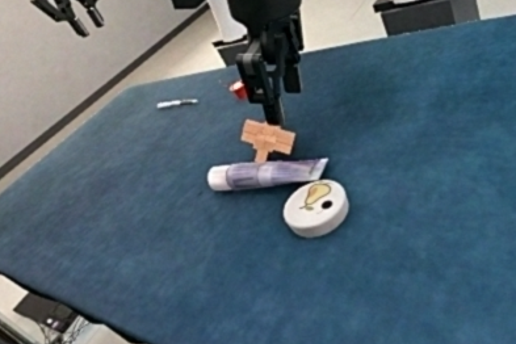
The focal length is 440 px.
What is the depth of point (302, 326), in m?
0.382
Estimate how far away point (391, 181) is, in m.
0.477
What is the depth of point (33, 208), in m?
0.871
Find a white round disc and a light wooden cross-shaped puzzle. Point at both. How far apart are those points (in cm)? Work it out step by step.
White round disc: at (314, 204), depth ≈ 47.4 cm
Light wooden cross-shaped puzzle: at (258, 137), depth ≈ 57.7 cm
Offset in the image plane ≈ 10.2 cm
Depth offset = 57.7 − 47.4 = 10.3 cm
Distance = √(offset in the image plane² + depth offset²) = √(10.2² + 10.3²) = 14.5 cm
